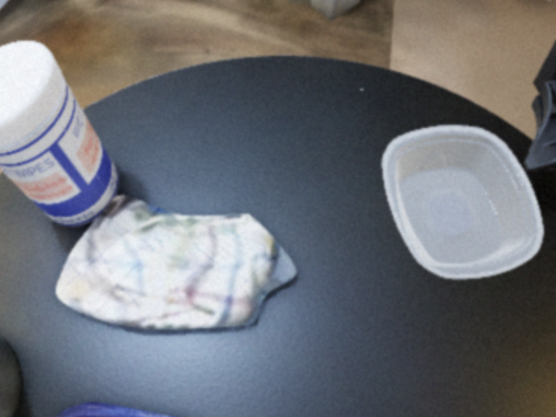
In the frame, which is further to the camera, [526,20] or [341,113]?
[526,20]

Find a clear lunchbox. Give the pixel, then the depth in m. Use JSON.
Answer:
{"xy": [469, 187], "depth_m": 0.523}

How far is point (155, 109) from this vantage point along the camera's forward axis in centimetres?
56.9

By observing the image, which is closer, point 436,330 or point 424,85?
point 436,330

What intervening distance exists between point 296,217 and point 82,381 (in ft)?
0.974

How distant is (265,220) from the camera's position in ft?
1.641

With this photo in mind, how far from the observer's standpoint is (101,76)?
1.595m

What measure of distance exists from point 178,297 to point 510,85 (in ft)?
5.499

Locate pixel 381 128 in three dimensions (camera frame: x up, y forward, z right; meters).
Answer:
(0.103, 0.559, 0.132)

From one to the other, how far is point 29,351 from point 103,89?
1.343m

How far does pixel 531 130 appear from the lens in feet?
4.976

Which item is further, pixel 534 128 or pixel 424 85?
pixel 534 128

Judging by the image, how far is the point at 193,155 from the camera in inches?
21.13

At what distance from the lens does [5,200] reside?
0.511m

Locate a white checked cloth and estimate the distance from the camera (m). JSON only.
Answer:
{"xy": [142, 286], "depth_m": 0.431}

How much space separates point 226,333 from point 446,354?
0.236 m

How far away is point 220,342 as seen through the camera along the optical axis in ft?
1.445

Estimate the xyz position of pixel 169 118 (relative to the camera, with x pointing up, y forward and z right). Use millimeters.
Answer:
(119, 562, -139)

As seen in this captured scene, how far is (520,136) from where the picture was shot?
1.852 feet
